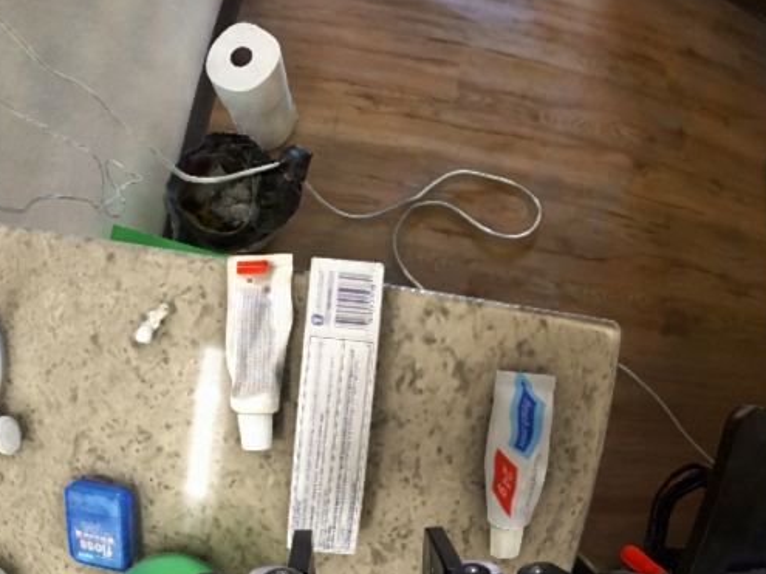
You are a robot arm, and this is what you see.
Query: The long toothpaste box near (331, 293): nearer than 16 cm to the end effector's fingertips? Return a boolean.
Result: true
